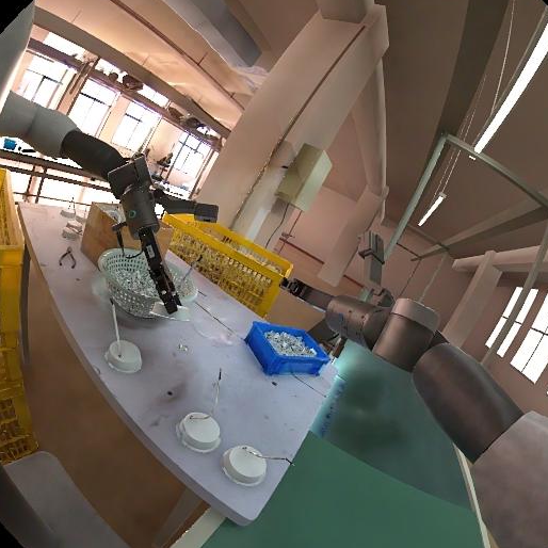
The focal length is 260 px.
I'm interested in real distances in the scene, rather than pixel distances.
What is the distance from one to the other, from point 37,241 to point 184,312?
1.936 ft

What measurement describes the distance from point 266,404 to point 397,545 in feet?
1.352

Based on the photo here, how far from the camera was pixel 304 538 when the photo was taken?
250 millimetres

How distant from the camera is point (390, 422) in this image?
0.705 metres

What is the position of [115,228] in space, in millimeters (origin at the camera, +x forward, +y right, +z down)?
(403, -285, -82)

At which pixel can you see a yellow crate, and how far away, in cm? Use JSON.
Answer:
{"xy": [21, 402], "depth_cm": 47.3}

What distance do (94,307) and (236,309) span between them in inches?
18.37

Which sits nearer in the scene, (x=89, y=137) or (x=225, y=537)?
(x=225, y=537)

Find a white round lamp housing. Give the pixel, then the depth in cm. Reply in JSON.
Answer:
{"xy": [123, 361], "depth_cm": 37.6}

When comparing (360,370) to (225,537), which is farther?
(360,370)

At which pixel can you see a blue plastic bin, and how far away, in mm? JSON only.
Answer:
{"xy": [264, 350], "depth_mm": 619}

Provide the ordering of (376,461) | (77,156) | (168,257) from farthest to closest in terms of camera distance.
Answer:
(168,257)
(376,461)
(77,156)

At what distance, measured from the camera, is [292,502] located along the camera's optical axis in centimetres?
31.9

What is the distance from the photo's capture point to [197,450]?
31.1cm

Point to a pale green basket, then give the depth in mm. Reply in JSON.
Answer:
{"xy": [106, 272], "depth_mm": 451}

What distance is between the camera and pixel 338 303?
0.346m

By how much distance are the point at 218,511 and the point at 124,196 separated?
20.69 inches

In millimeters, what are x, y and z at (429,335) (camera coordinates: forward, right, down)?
(246, 171, 68)

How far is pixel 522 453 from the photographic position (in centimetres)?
7.7

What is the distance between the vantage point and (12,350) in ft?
1.386

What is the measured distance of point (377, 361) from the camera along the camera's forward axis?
1216mm
